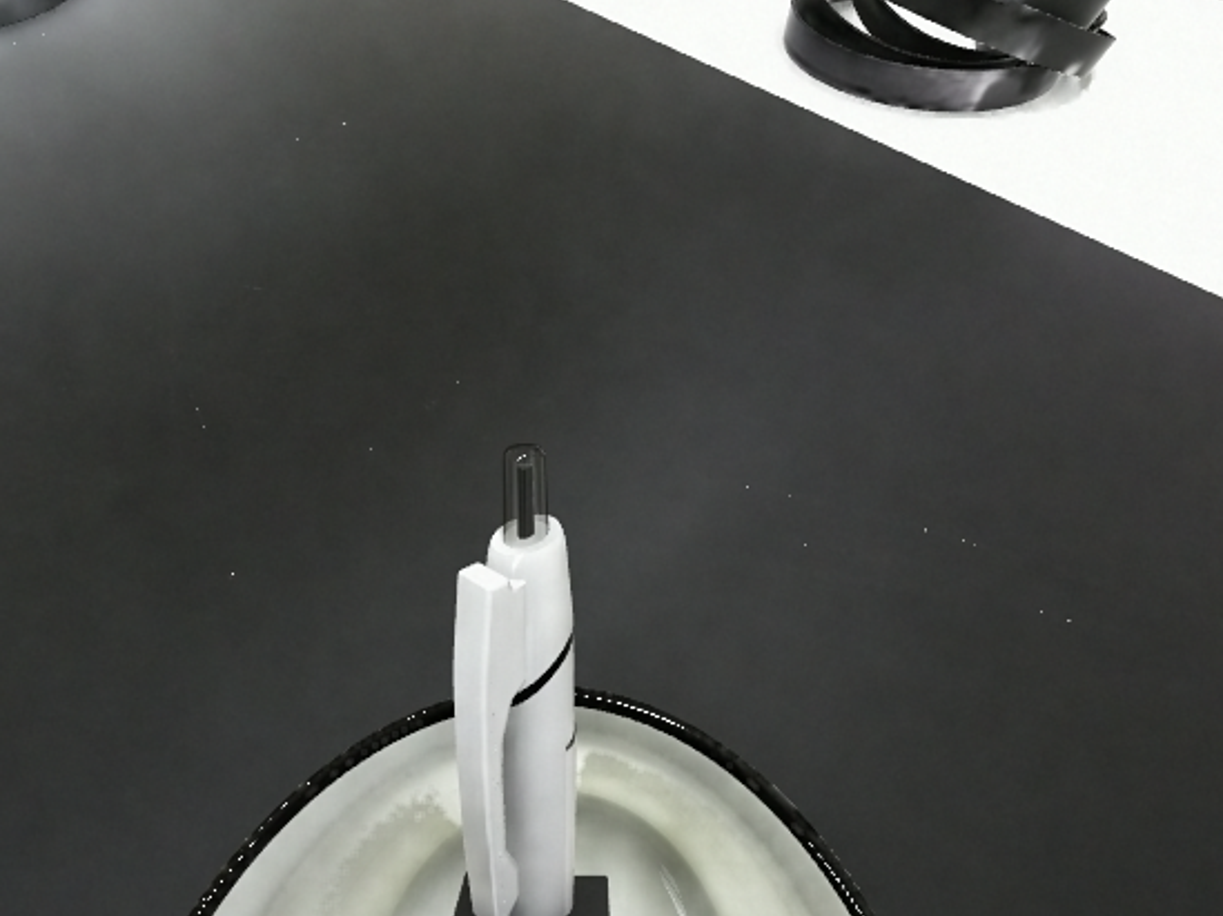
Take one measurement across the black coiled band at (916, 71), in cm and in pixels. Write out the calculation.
True size ≈ 17.3 cm
Opposite edges: (784, 30), (1022, 104)
Size in the image = sqrt((1022 - 784)^2 + (104 - 30)^2) = 249 px
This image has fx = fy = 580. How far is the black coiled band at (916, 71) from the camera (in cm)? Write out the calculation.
Depth = focal length * true size / size in the image = 580 * 17.3 / 249 = 40.3 cm
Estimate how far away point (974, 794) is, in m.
0.154
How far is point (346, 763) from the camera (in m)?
0.082
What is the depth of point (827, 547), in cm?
19.4
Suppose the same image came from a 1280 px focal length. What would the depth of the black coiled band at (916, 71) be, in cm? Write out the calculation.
Depth = focal length * true size / size in the image = 1280 * 17.3 / 249 = 88.9 cm
